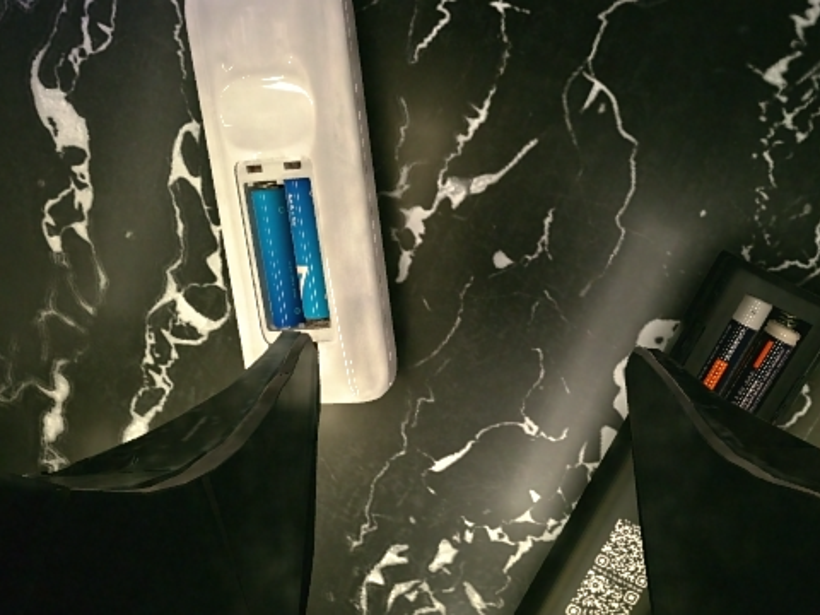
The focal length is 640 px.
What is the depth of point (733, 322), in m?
0.190
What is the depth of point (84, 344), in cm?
23.5
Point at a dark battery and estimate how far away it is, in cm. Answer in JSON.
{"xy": [714, 374], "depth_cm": 19.2}
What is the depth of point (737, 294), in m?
0.187
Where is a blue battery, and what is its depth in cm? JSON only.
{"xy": [272, 234], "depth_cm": 19.4}
